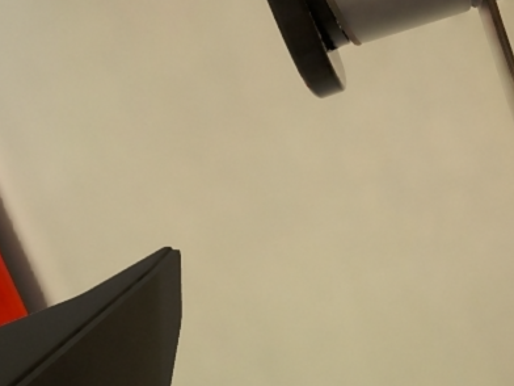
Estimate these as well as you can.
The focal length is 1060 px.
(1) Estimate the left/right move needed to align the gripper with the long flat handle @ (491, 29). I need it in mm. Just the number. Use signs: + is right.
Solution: 16
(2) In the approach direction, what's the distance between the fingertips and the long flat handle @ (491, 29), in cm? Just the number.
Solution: 5.1
